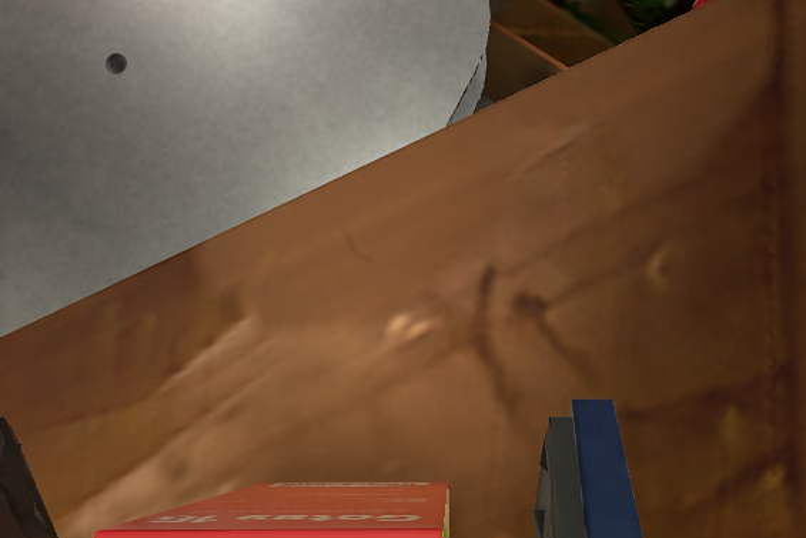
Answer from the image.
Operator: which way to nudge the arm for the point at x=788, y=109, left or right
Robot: Right, as far as I can tell.
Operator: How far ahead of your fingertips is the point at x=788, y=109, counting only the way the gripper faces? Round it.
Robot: 11 cm along the approach axis.
